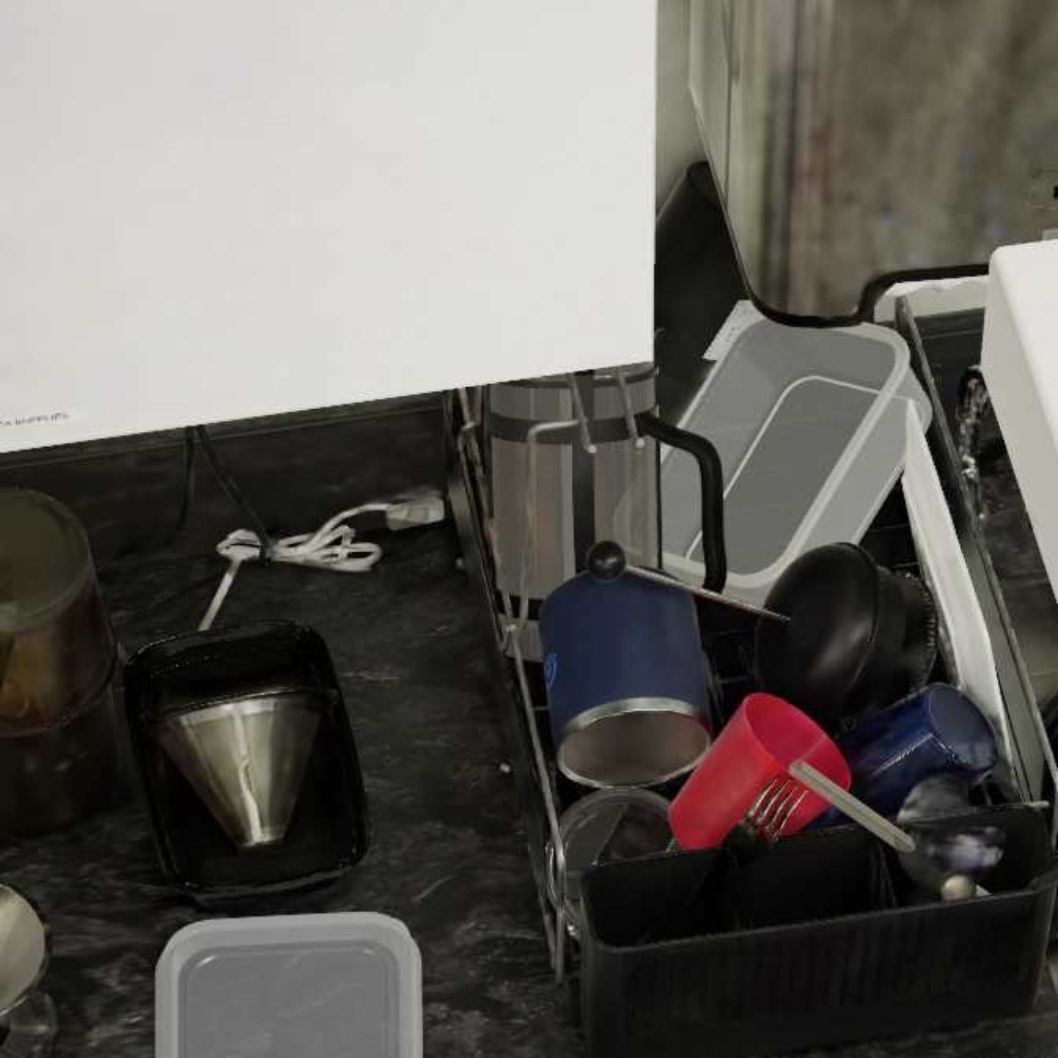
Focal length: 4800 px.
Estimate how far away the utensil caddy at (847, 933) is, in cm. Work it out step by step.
Actual size ≈ 26.3 cm
Edges: (580, 972), (1054, 903)
Apparent size = sqrt((1054 - 580)^2 + (972 - 903)^2) = 479 px
Depth = focal length * actual size / apparent size = 4800 * 26.3 / 479 = 263.5 cm
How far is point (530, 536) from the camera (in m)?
2.645
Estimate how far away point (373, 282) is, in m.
2.371
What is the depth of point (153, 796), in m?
2.791
